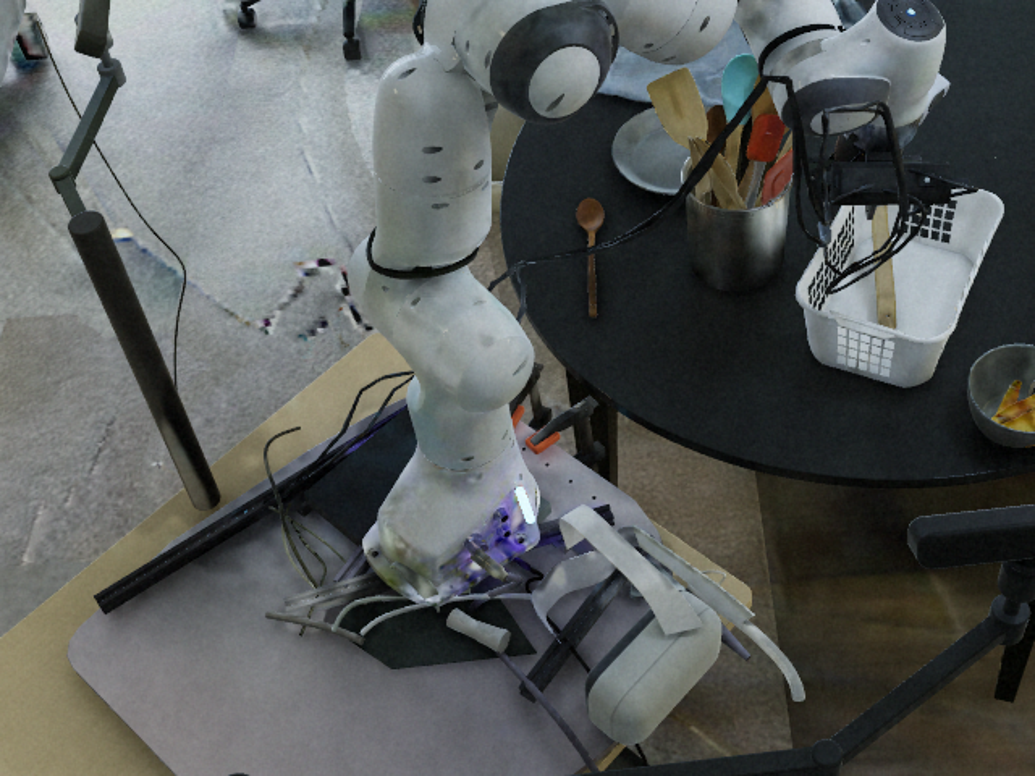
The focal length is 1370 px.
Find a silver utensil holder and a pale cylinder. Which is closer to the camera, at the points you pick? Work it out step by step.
Silver utensil holder: at (728, 244), depth ≈ 179.9 cm
Pale cylinder: at (492, 639), depth ≈ 155.5 cm
Compare the depths: 155.5 < 179.9
Closer to the camera: pale cylinder
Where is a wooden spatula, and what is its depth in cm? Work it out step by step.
Location: (675, 91)
Edge pixels: (659, 120), (701, 101)
Span in pixels = √((701 - 659)² + (120 - 101)²) = 46 px
Physical span ≈ 6.0 cm
Distance = focal length × physical span / span in pixels = 1370 × 6.0 / 46 = 178.7 cm
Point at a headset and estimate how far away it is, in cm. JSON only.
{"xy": [665, 634], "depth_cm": 144.6}
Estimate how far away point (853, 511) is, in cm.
251.2
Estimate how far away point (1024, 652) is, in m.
2.12
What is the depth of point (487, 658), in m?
1.57
